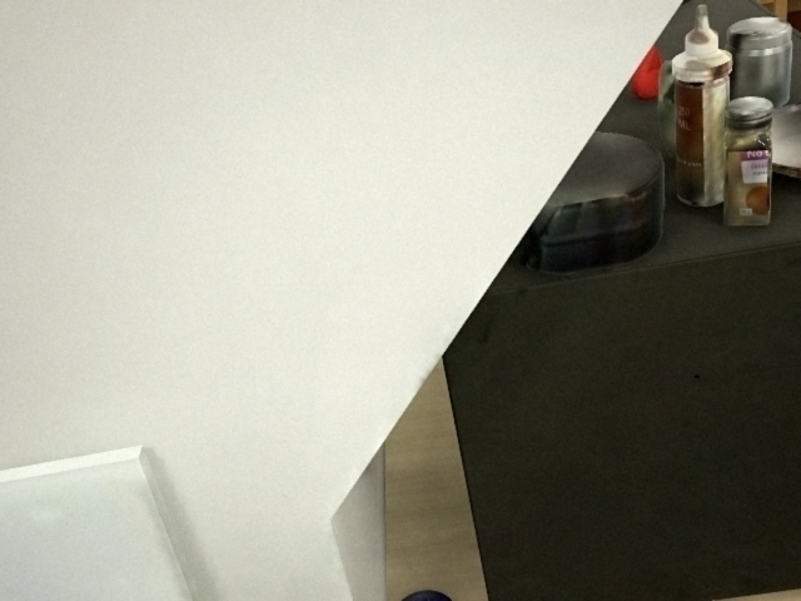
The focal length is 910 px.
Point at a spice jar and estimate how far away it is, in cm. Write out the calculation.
Position in the image: (747, 208)
Edges: (723, 178), (770, 178)
Size in pixels = 770 - 723 = 47 px
Physical size ≈ 3.4 cm
Distance from the camera = focal length × physical size / size in pixels = 910 × 3.4 / 47 = 65.8 cm
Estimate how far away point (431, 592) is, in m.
0.978
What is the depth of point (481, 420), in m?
0.772
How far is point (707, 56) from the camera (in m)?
0.691
